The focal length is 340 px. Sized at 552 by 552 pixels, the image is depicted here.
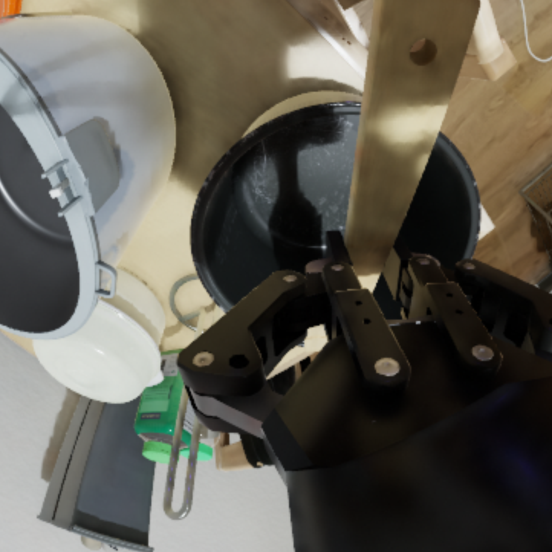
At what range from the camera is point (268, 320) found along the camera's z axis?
0.352 ft

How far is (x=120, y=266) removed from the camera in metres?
0.467

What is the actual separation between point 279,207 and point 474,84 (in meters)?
1.047

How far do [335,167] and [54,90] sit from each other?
0.948ft

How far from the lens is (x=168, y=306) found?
0.516 metres

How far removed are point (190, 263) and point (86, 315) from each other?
238 millimetres

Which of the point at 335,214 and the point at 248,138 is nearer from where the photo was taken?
the point at 248,138

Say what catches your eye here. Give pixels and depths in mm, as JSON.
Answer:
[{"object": "white rice cooker", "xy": [29, 156], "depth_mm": 284}, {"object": "metal paper towel holder", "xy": [178, 428], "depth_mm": 358}, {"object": "lidded plastic container", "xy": [142, 300], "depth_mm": 463}, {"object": "wooden spatula", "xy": [387, 123], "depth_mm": 85}]

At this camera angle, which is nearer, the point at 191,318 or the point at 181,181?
the point at 181,181

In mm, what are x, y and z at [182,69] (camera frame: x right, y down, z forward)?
(-101, -206, 292)

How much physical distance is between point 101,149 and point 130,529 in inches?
22.04

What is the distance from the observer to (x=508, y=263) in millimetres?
1452

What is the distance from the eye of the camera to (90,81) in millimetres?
172

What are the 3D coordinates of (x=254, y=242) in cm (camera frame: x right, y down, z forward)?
(-2.5, -3.9, 39.1)

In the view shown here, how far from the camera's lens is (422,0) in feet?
0.169

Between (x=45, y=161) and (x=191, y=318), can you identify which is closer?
(x=45, y=161)

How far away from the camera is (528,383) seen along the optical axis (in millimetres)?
42

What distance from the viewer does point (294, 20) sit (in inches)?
10.17
